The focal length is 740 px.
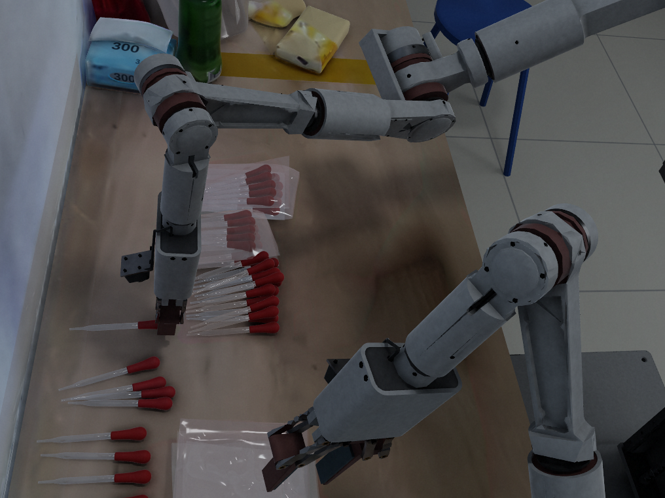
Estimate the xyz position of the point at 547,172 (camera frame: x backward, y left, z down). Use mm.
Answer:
(-2335, -683, -244)

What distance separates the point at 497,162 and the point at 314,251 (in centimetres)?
141.0

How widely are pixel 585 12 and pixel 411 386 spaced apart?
54.7 centimetres

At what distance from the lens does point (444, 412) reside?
0.933 m

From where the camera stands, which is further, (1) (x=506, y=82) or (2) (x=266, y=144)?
(1) (x=506, y=82)

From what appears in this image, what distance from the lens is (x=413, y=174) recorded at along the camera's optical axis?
46.57 inches

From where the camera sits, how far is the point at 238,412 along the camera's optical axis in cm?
89.1

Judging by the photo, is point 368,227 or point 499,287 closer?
point 499,287

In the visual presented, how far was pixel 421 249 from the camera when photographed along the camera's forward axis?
3.576 feet

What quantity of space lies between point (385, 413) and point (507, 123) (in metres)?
2.043

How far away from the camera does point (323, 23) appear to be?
1.335 meters

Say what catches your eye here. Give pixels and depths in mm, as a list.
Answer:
- red dropper (254, 292): 973 mm

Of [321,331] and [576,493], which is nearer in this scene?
[576,493]

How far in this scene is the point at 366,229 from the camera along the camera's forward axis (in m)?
1.096

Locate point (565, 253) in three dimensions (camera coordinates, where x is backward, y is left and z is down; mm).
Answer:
(-476, -151, 3)

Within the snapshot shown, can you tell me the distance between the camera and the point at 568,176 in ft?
7.676

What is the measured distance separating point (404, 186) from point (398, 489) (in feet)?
1.590

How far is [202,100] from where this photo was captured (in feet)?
2.272
